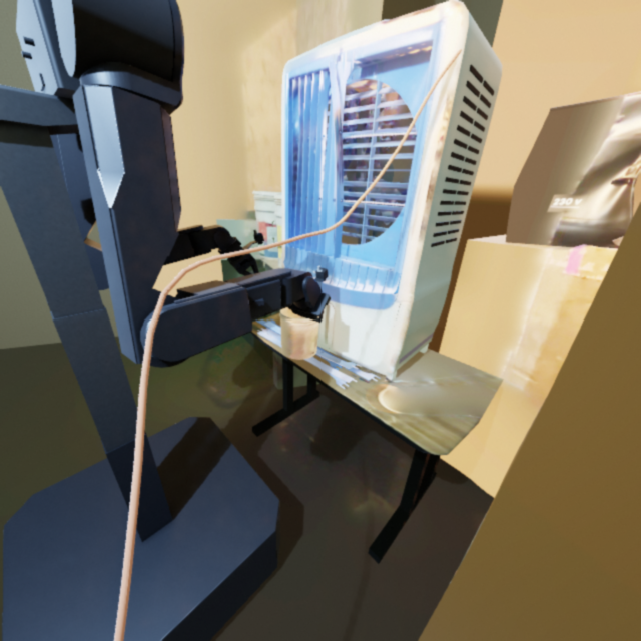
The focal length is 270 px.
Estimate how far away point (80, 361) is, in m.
0.513
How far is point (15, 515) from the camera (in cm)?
79.4
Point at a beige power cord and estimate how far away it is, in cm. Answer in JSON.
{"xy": [126, 576], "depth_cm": 21.1}
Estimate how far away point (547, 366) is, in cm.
87.4
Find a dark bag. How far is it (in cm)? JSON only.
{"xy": [587, 140], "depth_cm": 72.8}
